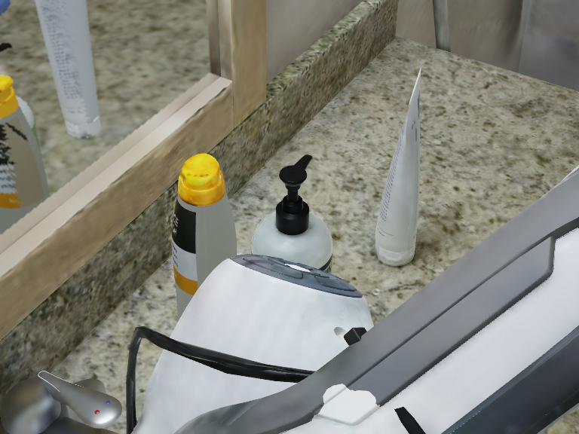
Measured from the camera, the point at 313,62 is 108 centimetres away.
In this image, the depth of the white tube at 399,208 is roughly 89 centimetres.
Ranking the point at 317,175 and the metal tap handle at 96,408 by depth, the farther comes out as the point at 317,175.
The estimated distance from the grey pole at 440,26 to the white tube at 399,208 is 43 centimetres.
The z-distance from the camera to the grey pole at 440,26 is 123 centimetres.
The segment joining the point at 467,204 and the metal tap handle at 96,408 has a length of 50 centimetres.
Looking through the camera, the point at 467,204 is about 101 centimetres away.
